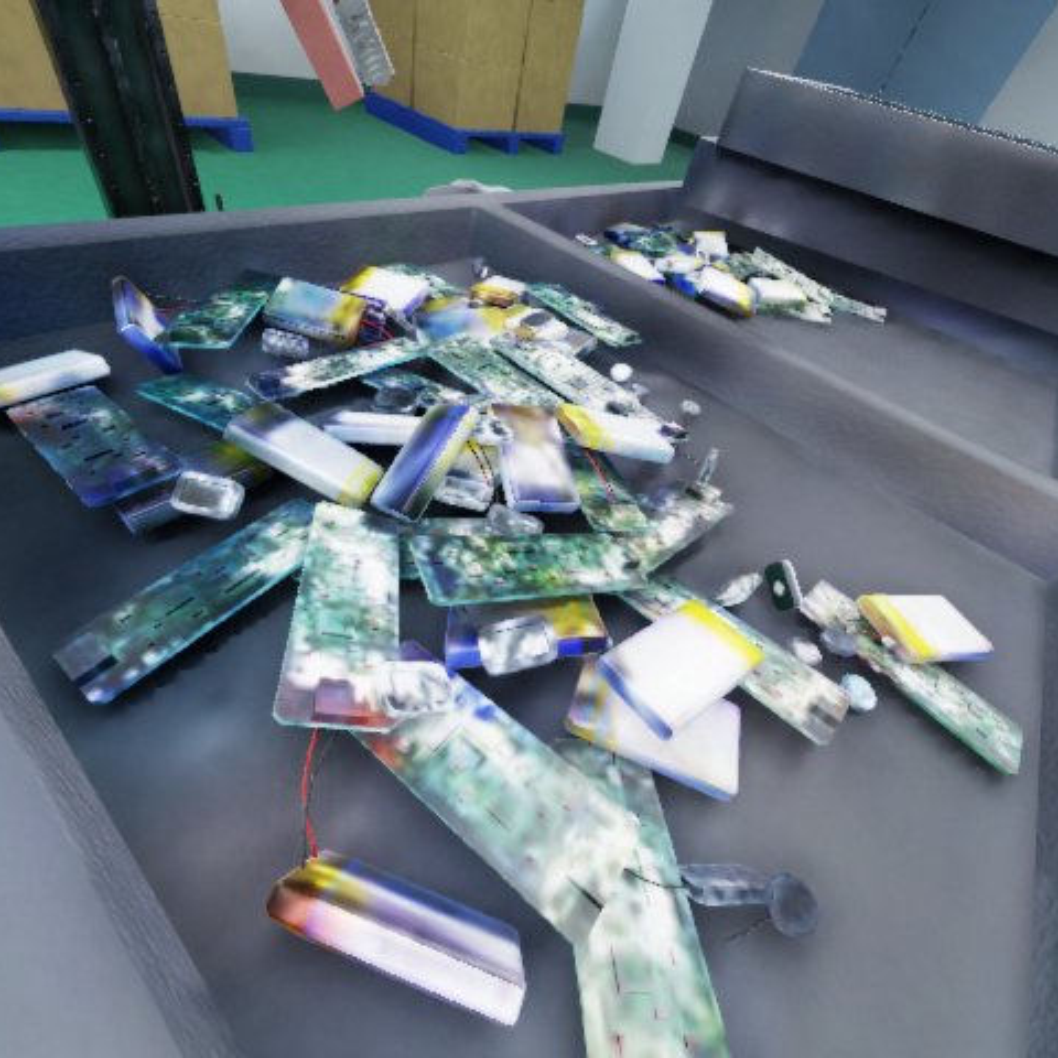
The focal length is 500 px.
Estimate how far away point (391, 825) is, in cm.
8.0
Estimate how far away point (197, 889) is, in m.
0.07
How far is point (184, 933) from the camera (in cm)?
6.7
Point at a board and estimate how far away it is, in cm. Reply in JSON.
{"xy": [532, 790], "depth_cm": 7.7}
